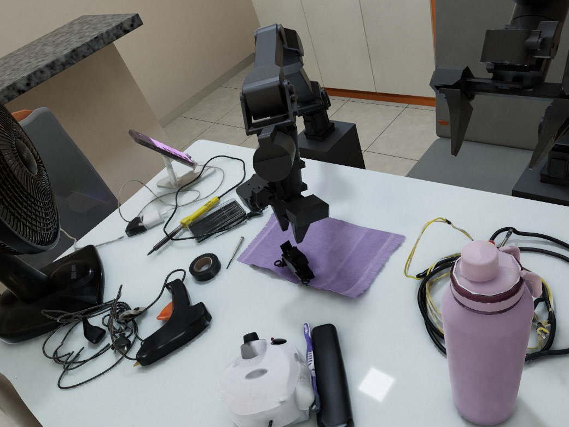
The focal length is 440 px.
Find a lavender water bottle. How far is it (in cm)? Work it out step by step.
Pixel: (495, 362)
Edge pixels: (446, 352), (525, 354)
Size in pixels = √((525 − 446)² + (354 − 352)²) = 79 px
Real size ≈ 8.3 cm
Distance from the camera = focal length × real size / size in pixels = 440 × 8.3 / 79 = 46.2 cm
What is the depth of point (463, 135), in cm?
54.7
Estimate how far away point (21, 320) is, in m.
0.936
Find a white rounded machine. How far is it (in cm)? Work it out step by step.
Pixel: (265, 394)
Edge pixels: (219, 395), (308, 366)
Size in pixels = √((308 − 219)² + (395 − 366)²) = 94 px
Real size ≈ 13.3 cm
Distance from the camera = focal length × real size / size in pixels = 440 × 13.3 / 94 = 62.3 cm
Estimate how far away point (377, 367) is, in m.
0.691
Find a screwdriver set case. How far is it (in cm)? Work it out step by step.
Pixel: (218, 215)
Edge pixels: (191, 234), (240, 205)
Size in pixels = √((240 − 191)² + (234 − 205)²) = 57 px
Real size ≈ 13.3 cm
Distance from the camera = focal length × real size / size in pixels = 440 × 13.3 / 57 = 102.7 cm
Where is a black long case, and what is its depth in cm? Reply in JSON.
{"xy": [336, 423], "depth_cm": 61.9}
